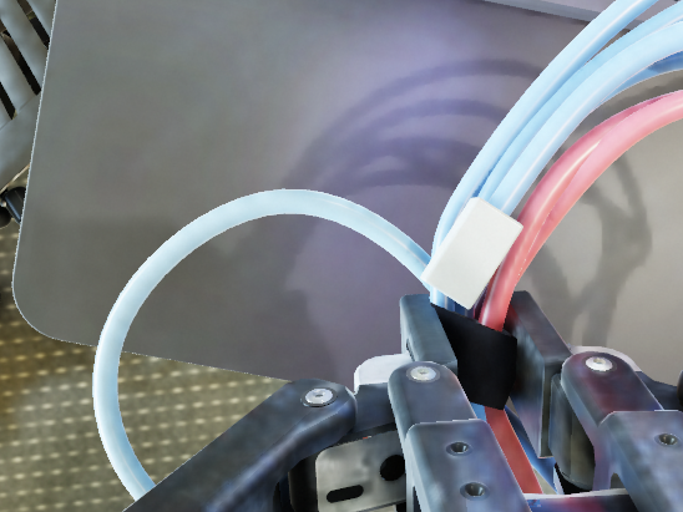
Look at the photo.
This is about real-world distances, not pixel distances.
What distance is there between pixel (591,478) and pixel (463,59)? Approx. 19 centimeters
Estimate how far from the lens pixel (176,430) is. Approx. 100 centimeters
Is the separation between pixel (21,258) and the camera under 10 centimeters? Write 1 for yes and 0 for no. 0
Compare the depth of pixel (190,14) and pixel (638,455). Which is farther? Pixel (190,14)
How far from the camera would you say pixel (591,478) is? Approx. 13 centimeters
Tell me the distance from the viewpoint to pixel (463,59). Approx. 28 centimeters
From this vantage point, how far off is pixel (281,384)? Approx. 99 centimeters
